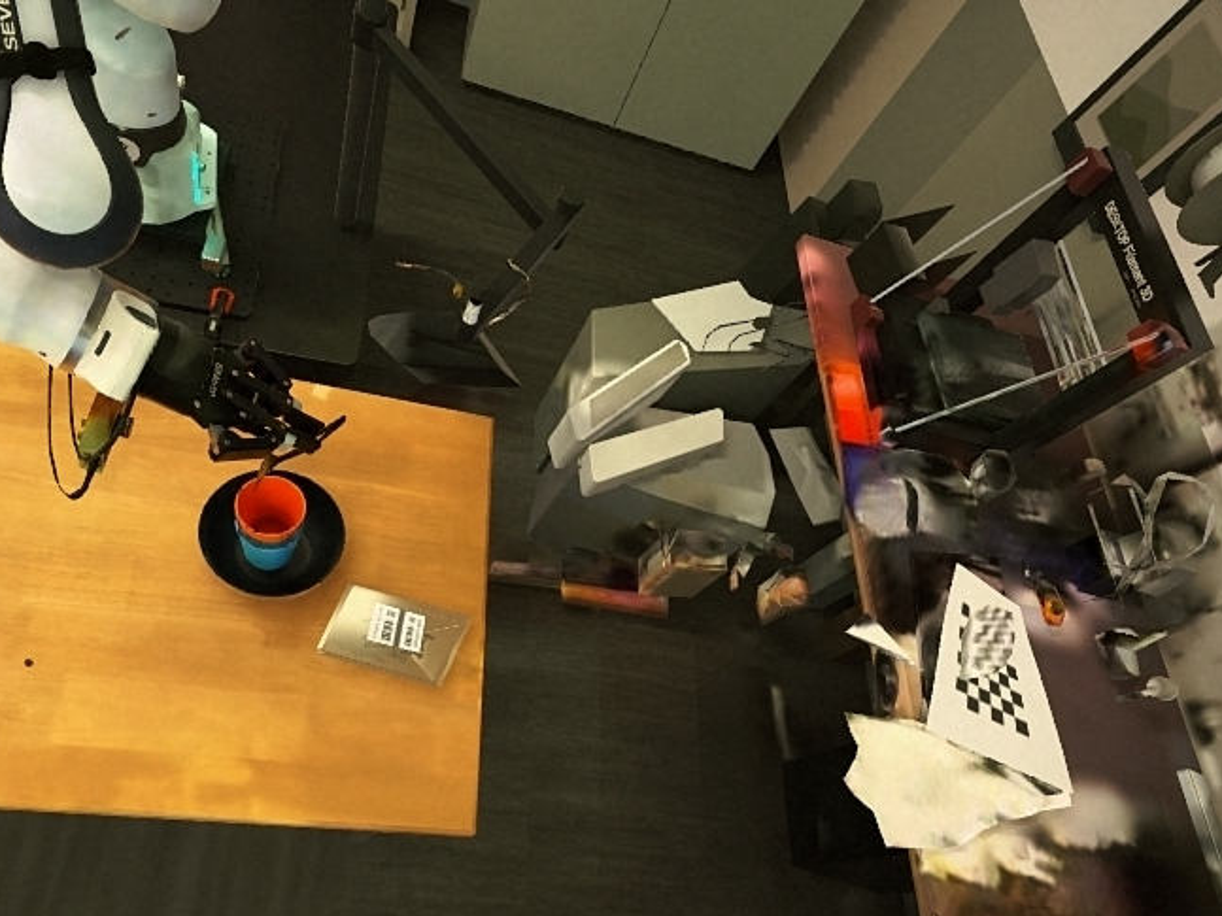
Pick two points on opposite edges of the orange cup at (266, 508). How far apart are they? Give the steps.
Physical size ~ 7.8 cm
Opposite edges: (236, 508), (305, 508)
Size in pixels = 305 - 236 = 69 px
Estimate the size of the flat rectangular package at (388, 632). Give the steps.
Physical size ~ 16.1 cm
Opposite edges: (332, 617), (456, 652)
Size in pixels = sqrt((456 - 332)**2 + (652 - 617)**2) = 129 px
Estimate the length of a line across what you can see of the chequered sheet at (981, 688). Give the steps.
Physical size ~ 18.5 cm
Opposite edges: (922, 706), (1038, 671)
Size in pixels = sqrt((1038 - 922)**2 + (706 - 671)**2) = 121 px
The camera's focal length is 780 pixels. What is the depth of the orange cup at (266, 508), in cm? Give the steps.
Depth = focal length * physical size / size in pixels = 780 * 7.8 / 69 = 88.2 cm
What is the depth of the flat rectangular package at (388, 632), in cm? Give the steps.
Depth = focal length * physical size / size in pixels = 780 * 16.1 / 129 = 97.3 cm
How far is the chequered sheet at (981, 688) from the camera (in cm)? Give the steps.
Depth = focal length * physical size / size in pixels = 780 * 18.5 / 121 = 119.3 cm
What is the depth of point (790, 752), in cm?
194.4
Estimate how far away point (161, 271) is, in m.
1.128
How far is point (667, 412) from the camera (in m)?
1.810
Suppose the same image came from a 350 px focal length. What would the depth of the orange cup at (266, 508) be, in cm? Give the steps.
Depth = focal length * physical size / size in pixels = 350 * 7.8 / 69 = 39.6 cm
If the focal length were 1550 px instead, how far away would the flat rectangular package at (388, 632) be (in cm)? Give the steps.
Depth = focal length * physical size / size in pixels = 1550 * 16.1 / 129 = 193.4 cm
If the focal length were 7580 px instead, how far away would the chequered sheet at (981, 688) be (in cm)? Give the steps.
Depth = focal length * physical size / size in pixels = 7580 * 18.5 / 121 = 1158.9 cm
